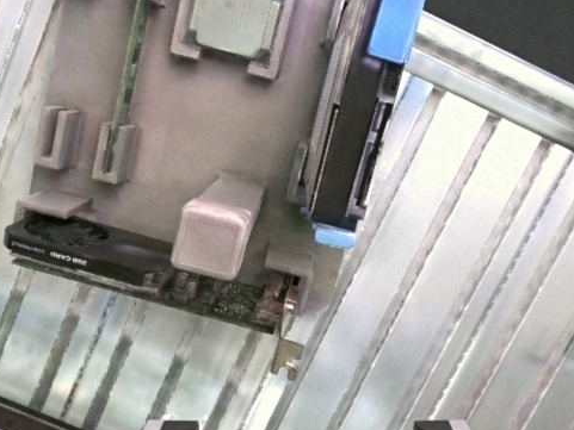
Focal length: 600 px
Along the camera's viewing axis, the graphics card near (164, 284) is 13.3 inches out.
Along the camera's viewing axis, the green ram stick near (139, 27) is 13.9 inches out.
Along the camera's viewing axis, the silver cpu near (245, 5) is 13.9 inches out.
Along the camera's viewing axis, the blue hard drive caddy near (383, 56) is 8.7 inches out.
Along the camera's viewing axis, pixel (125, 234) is 14.4 inches out.
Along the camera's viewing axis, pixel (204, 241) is 9.9 inches out.
